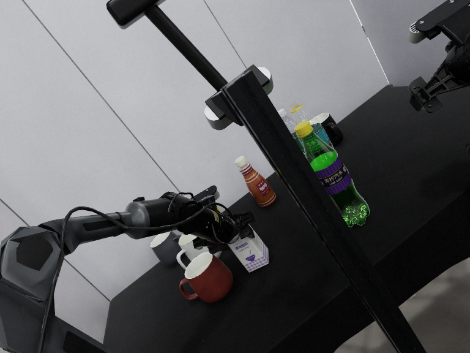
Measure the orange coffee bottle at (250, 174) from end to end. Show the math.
Real size: about 16.7 cm
Endpoints: (239, 157), (270, 205)
Size in the image = sqrt((270 - 239)^2 + (205 - 157)^2) = 57 px
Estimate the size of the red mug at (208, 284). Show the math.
Real size: about 11.1 cm
Endpoints: (188, 264), (222, 298)
Size in the image = sqrt((222 - 188)^2 + (298 - 264)^2) = 48 px
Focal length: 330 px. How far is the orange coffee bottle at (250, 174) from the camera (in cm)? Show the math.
Distance = focal length * real size / size in the image = 330 * 16.7 / 57 = 96.7 cm
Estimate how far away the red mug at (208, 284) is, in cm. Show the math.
Distance = focal length * real size / size in the image = 330 * 11.1 / 48 = 76.3 cm
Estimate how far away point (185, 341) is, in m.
0.71
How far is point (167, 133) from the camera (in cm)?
102.5
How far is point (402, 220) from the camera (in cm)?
61.9
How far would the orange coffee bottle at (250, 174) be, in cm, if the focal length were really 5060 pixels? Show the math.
Distance = focal length * real size / size in the image = 5060 * 16.7 / 57 = 1482.5 cm
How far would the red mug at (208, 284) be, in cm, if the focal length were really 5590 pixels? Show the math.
Distance = focal length * real size / size in the image = 5590 * 11.1 / 48 = 1292.7 cm
